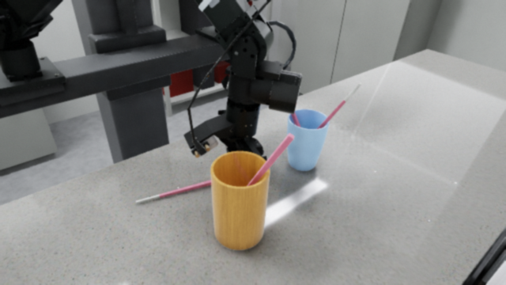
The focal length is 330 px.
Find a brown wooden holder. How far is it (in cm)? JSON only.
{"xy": [231, 196], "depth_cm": 42.7}
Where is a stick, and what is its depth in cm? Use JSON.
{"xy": [202, 184], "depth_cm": 60.1}
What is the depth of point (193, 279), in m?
0.451
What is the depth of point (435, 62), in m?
1.207
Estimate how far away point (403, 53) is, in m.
2.187
